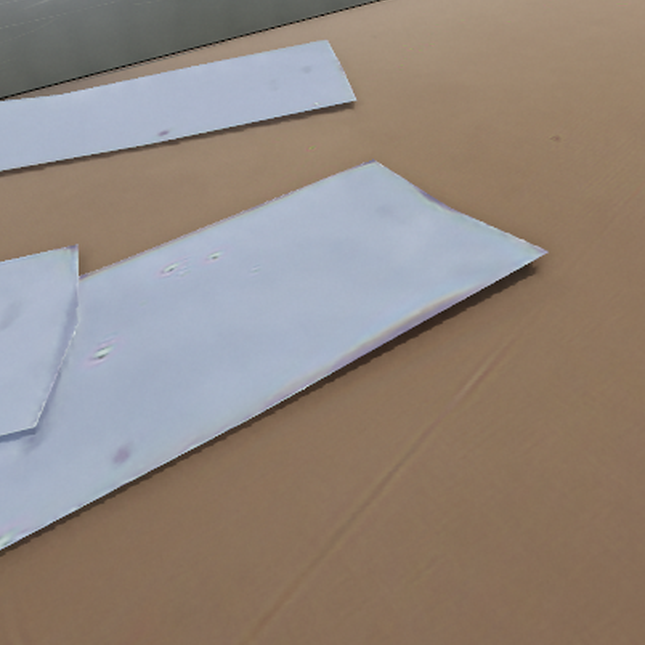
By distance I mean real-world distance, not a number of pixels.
distance from the point at (x=361, y=443) to the point at (x=227, y=222) is roughly 0.143 m
Of the point at (x=268, y=570) and the point at (x=629, y=291), the more distant from the viewpoint is the point at (x=629, y=291).
Between the point at (x=268, y=570) and the point at (x=629, y=291), the distance is 0.168 m.
From the camera's viewpoint, the farther of the point at (x=143, y=299) and the point at (x=257, y=153) is the point at (x=257, y=153).
From the viewpoint of this photo, the point at (x=621, y=352) is 0.196 m away.
The point at (x=227, y=222) has a depth from the camera of 0.277 m.
The distance separating the point at (x=143, y=299) and the point at (x=621, y=352) is roughly 0.190 m.
